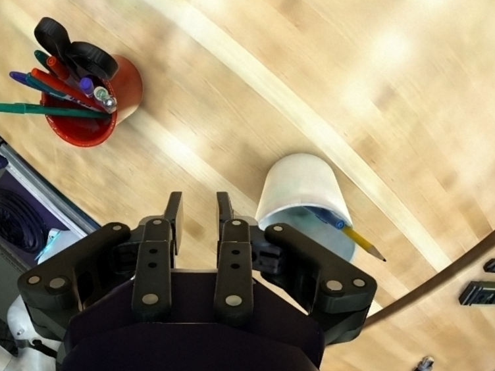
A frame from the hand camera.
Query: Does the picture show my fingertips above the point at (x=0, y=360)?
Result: Yes.
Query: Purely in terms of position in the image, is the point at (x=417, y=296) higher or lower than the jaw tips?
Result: Lower.
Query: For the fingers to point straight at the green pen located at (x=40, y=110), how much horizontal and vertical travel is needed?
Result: Left: 0.163 m / up: 0.042 m.
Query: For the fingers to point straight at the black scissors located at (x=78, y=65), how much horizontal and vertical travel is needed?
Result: Left: 0.095 m / up: 0.084 m.
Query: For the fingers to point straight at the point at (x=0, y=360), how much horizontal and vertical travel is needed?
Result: Left: 0.305 m / down: 0.311 m.
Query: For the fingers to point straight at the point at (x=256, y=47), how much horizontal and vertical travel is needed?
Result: Right: 0.055 m / up: 0.097 m.
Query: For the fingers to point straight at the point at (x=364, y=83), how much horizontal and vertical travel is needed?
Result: Right: 0.168 m / up: 0.066 m.
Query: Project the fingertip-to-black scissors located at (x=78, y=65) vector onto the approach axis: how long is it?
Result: 0.072 m.
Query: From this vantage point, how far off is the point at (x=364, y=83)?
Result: 0.314 m.
